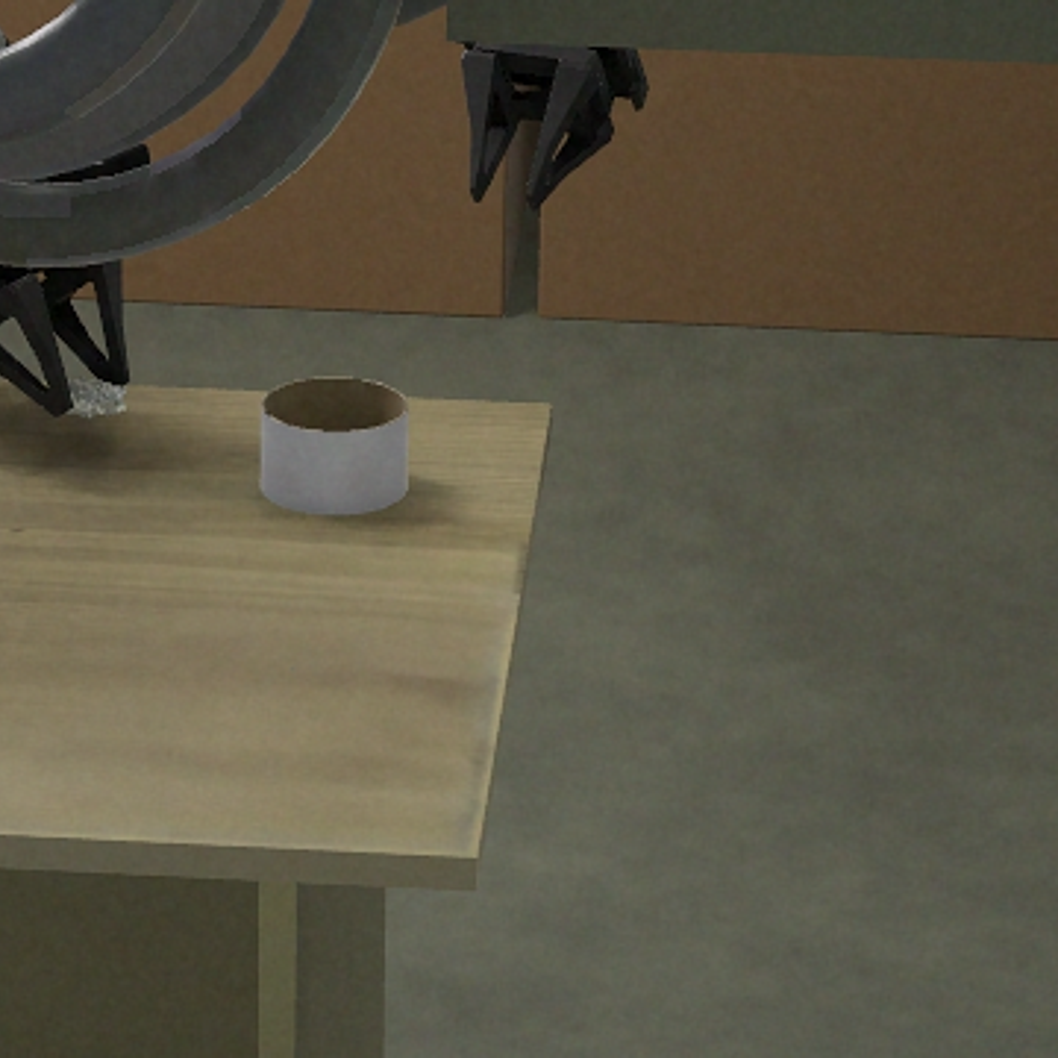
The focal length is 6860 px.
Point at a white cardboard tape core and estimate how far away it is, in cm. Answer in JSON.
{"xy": [354, 439], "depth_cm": 366.4}
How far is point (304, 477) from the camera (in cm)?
367.5
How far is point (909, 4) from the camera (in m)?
2.231
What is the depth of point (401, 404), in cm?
371.2
